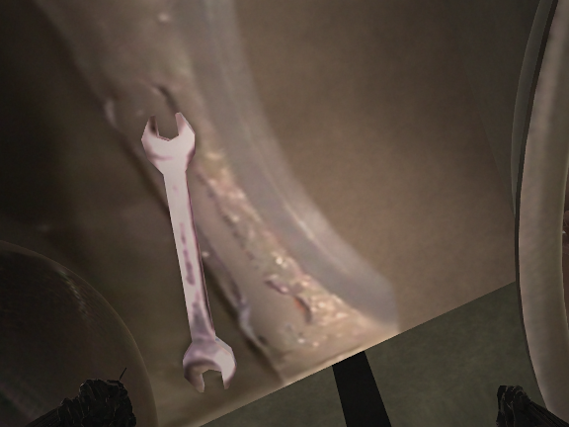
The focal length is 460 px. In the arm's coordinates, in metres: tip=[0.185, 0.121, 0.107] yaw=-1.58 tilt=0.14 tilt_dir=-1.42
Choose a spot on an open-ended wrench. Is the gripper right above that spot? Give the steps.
Open-ended wrench: pixel (222, 361)
Where the gripper would land: (274, 178)
Error right in the image: about -0.034 m
Error up in the image: about -0.112 m
Image right, in the arm's axes = (cos(yaw), sin(yaw)) = (cos(-1.58), sin(-1.58)) = (-0.009, -1.000)
Image up, in the arm's axes = (-sin(yaw), cos(yaw)) = (1.000, -0.009)
Move = error right * image right + error up * image up = -0.034 * (-0.009, -1.000) + (-0.112) * (1.000, -0.009) = (-0.112, 0.035) m
Target = tip + move = (0.185, 0.121) + (-0.112, 0.035) = (0.073, 0.156) m
Length of the move = sqrt((-0.112)^2 + 0.035^2) = 0.117 m
Lined up (within 0.02 m)? 0.117 >= 0.02, so no
